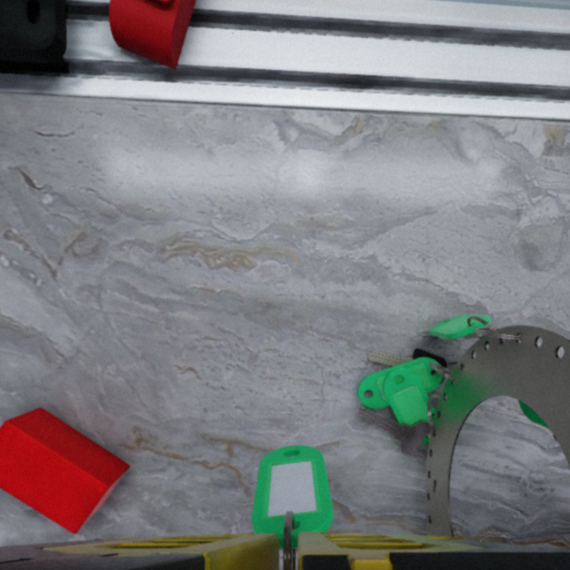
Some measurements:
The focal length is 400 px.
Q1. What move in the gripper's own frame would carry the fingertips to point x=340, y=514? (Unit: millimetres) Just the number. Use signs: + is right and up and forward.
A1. (23, -46, 155)

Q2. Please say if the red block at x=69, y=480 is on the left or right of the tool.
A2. left

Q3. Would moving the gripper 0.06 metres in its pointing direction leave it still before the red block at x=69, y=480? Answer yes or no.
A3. Yes

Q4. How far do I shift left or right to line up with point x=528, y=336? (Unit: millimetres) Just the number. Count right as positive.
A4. 84

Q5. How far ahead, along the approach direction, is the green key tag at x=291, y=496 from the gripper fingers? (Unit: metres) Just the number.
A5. 0.024

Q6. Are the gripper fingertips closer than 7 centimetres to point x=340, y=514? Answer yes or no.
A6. No

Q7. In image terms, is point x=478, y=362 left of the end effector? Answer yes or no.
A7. No

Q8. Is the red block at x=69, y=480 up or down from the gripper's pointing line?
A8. down

